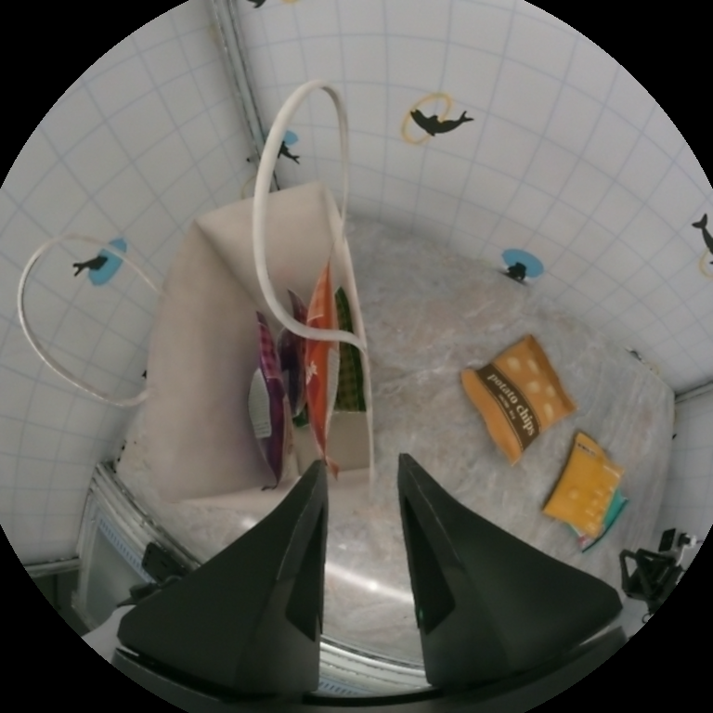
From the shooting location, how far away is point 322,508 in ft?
0.252

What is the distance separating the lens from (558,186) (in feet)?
0.876

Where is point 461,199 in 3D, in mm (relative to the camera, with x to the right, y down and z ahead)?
(182, -272, 390)

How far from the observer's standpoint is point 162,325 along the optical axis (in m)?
0.149

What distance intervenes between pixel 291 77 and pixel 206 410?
1.685 ft

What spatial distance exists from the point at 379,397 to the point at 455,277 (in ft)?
0.852

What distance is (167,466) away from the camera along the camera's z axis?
0.121m

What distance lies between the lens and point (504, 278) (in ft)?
1.490

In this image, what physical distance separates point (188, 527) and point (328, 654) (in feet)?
1.017

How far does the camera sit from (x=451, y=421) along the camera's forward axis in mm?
371

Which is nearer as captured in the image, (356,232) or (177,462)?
(177,462)

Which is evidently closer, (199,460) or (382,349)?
(199,460)

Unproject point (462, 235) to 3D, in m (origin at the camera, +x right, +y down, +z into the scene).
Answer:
(0.205, -0.234, 0.462)

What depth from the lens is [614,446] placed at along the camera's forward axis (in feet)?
1.084

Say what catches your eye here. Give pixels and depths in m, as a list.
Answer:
- orange candy bag (320, 371): 0.168 m
- orange snack bag (523, 388): 0.345 m
- purple candy bag (268, 376): 0.206 m

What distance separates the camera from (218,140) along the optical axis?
342 mm

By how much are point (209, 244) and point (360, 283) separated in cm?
29.0

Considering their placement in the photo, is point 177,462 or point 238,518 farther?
point 238,518
